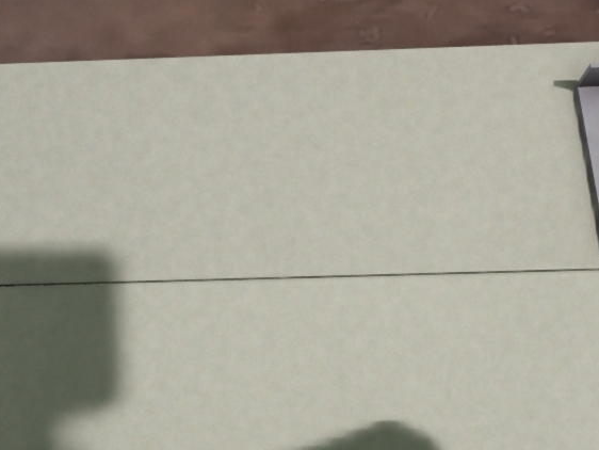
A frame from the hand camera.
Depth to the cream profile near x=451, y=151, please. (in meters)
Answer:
0.164
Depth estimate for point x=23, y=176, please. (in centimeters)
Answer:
17.0
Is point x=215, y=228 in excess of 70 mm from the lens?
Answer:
Yes
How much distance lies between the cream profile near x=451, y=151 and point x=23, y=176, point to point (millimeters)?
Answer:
129
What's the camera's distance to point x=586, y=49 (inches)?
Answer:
6.9
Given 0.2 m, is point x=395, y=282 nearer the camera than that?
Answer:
Yes
